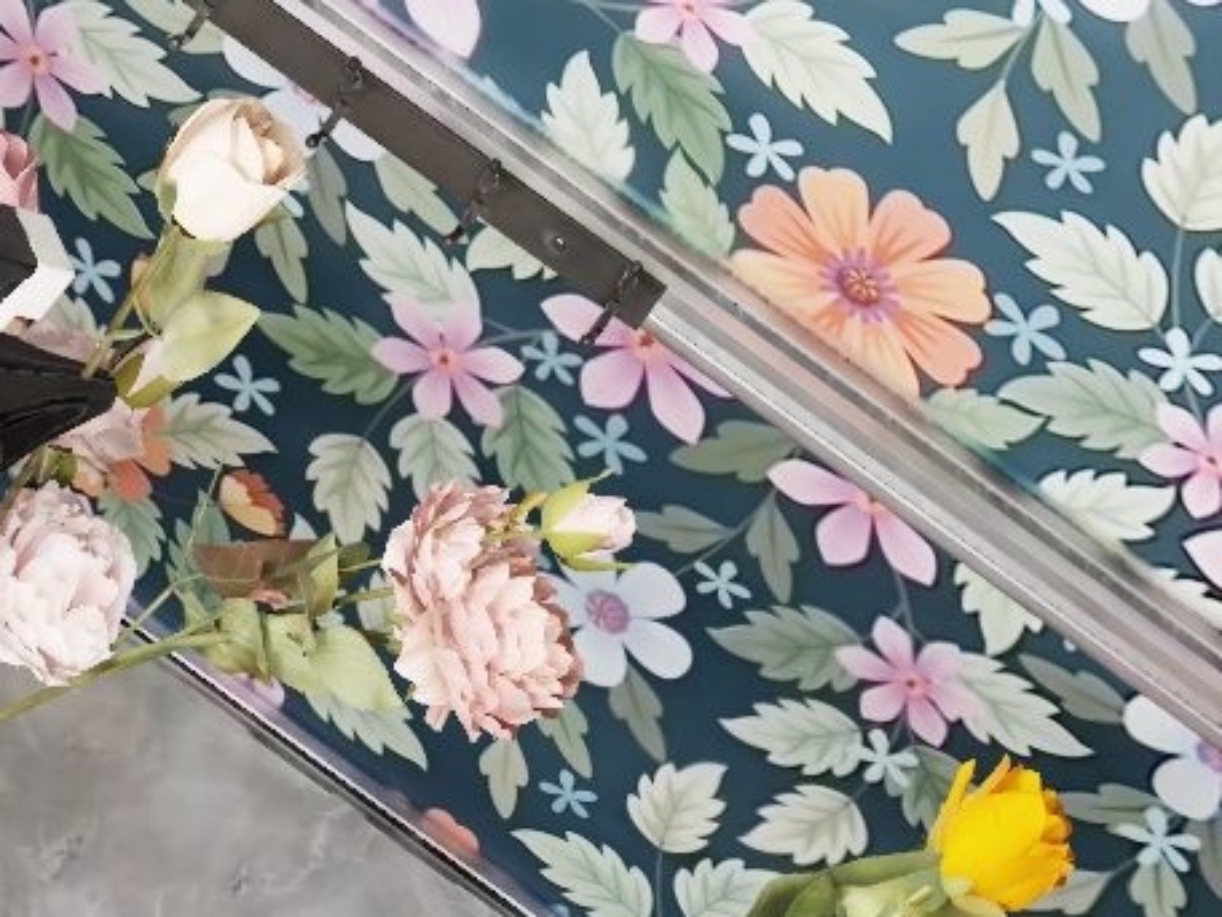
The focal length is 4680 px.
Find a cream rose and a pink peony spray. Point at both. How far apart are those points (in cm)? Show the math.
Cream rose: pixel (202, 164), depth ~ 169.7 cm
Pink peony spray: pixel (472, 612), depth ~ 176.8 cm
Gap in the image plane ~ 19.0 cm
Depth gap = 176.8 - 169.7 = 7.1 cm
Distance = sqrt(gap in the image plane**2 + depth gap**2) = sqrt(19.0**2 + 7.1**2) = 20.3 cm
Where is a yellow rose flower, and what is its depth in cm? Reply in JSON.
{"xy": [960, 883], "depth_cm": 189.9}
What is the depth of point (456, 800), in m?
2.359
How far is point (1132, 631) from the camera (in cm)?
202.5
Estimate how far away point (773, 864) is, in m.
2.279
